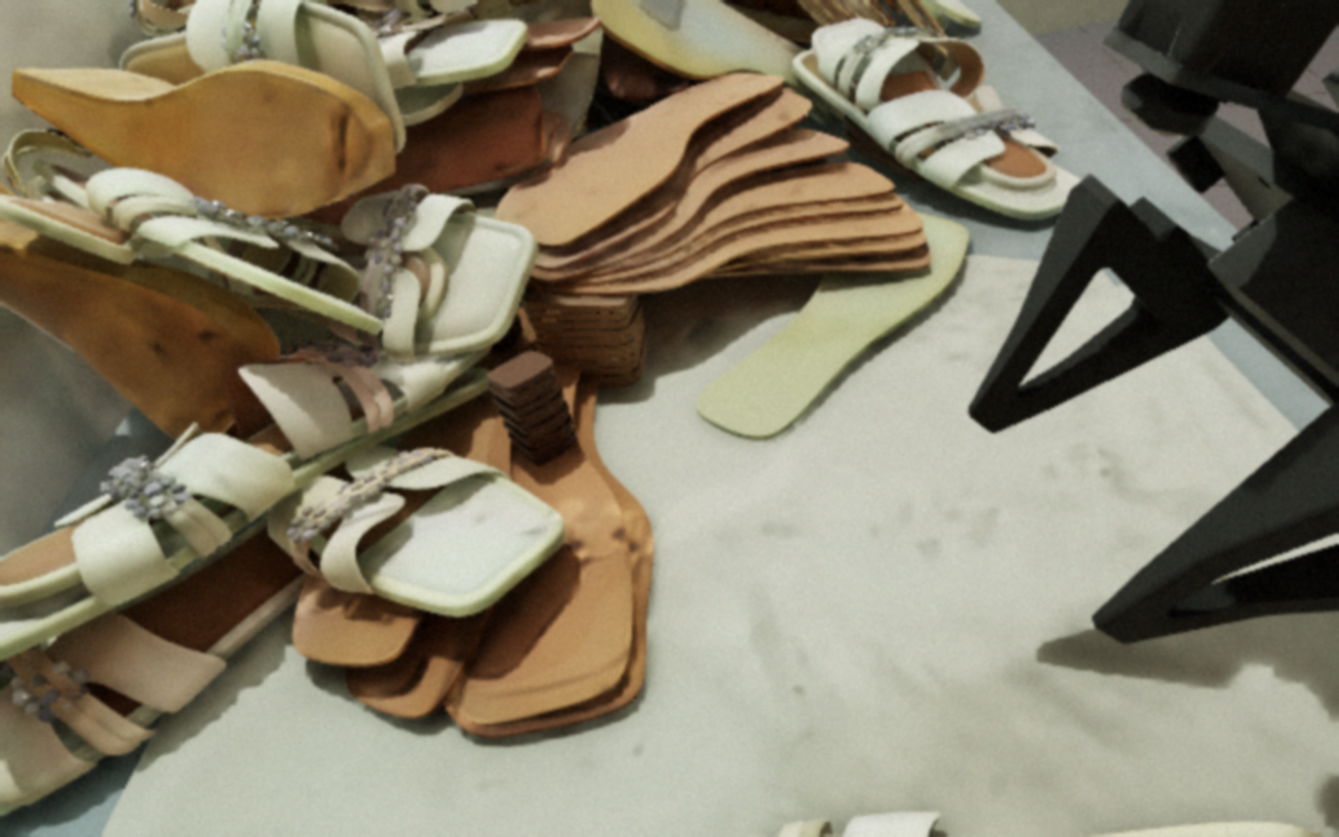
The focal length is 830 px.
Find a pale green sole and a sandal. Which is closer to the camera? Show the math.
Pale green sole: at (773, 409), depth ≈ 42.7 cm
Sandal: at (863, 68), depth ≈ 61.5 cm
Comparison: 42.7 < 61.5
Closer to the camera: pale green sole
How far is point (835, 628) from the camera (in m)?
0.33
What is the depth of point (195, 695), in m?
0.36
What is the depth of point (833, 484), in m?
0.39
